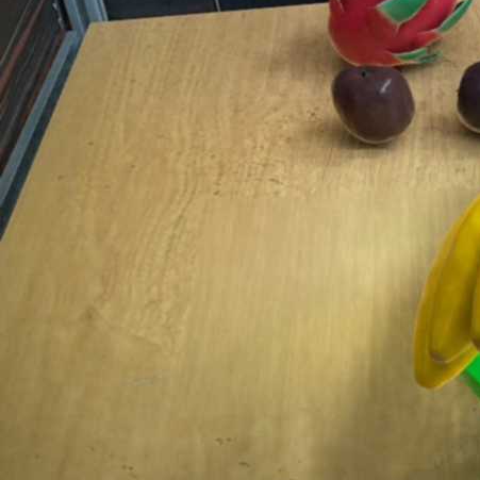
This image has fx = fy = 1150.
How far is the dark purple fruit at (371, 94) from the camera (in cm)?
86.2
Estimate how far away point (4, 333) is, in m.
0.740
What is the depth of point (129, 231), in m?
0.816
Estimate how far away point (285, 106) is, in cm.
93.2
